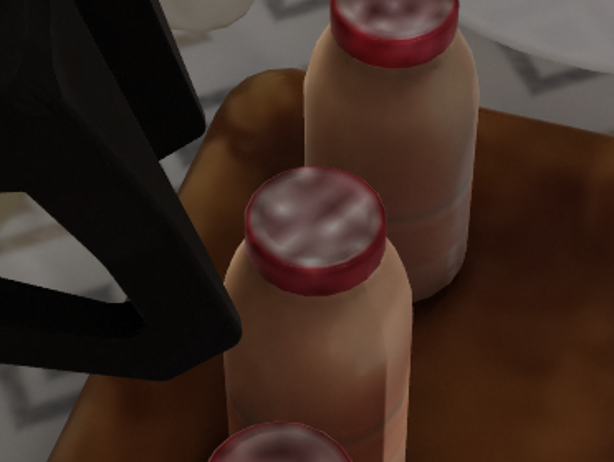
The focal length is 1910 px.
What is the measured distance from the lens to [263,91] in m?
0.475

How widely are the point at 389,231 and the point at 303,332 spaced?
0.220 ft

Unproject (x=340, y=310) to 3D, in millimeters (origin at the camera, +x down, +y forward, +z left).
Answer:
(14, 346, -6)

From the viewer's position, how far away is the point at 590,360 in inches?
16.62

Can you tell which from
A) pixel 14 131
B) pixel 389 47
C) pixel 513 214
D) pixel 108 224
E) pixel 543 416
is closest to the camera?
pixel 14 131

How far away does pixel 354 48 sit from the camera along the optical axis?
14.88 inches

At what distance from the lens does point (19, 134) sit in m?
0.188

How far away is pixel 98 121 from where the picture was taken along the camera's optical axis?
0.653 ft

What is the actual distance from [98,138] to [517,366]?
237 millimetres

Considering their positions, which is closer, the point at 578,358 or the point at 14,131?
the point at 14,131

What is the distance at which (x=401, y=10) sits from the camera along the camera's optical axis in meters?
0.380

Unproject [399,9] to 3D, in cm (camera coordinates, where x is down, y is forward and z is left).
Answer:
(-4.4, 38.0, -1.8)

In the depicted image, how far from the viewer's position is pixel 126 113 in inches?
8.41

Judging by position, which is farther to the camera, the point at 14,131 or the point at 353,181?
the point at 353,181

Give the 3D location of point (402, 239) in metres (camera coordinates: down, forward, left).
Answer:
(0.002, 0.411, -0.021)

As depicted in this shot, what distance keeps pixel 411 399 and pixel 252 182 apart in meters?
0.072

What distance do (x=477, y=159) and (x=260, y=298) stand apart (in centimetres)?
12.6

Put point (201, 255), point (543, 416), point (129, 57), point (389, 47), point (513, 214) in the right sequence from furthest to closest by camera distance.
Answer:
1. point (513, 214)
2. point (543, 416)
3. point (389, 47)
4. point (129, 57)
5. point (201, 255)

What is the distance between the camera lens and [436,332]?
1.402ft

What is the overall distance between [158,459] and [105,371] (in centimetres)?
15.9

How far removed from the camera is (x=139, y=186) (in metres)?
0.212

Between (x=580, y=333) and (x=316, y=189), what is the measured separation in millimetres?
101

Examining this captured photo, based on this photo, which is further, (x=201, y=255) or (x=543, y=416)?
(x=543, y=416)
